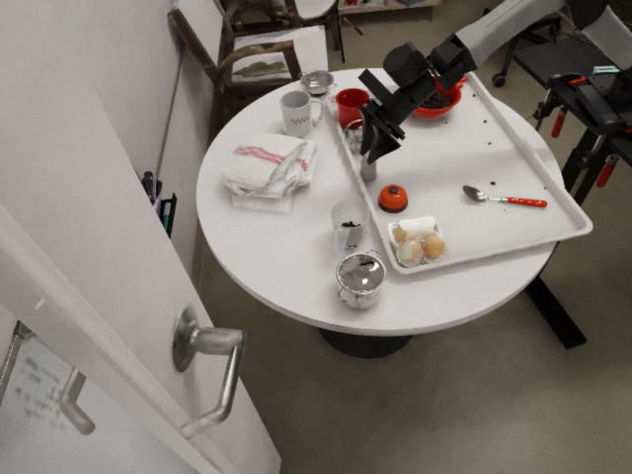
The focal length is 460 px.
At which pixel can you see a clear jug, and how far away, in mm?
(343, 211), 1030 mm

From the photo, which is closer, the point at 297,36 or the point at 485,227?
the point at 485,227

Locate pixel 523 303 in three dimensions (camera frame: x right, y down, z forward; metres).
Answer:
(0.773, 0.248, 1.718)

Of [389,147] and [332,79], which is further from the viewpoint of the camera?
[332,79]

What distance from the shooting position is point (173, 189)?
1.66m

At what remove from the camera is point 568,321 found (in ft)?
5.25

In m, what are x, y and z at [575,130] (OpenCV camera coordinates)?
(1.282, -0.525, 2.288)

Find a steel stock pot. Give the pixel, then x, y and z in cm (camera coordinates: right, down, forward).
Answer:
(365, 299), at (9.7, 12.2, 90.0)

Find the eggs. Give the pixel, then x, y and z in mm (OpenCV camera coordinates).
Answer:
(419, 228), at (213, -17, 954)

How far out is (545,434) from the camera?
1.43 metres

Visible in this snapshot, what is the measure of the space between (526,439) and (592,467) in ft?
0.61

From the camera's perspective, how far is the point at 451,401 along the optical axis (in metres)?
1.51

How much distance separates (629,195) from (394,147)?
1570 mm

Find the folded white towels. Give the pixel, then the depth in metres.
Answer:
(281, 200), 1.116 metres

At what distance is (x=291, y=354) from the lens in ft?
5.42

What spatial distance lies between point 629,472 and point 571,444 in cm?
16.1

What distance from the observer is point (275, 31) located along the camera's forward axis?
2.30 m

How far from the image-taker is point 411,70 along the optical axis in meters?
0.87

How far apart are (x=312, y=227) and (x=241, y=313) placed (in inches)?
32.01

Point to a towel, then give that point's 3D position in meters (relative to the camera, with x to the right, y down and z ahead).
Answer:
(250, 169), at (-0.156, -0.161, 1.100)

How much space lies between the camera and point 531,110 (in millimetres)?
2407
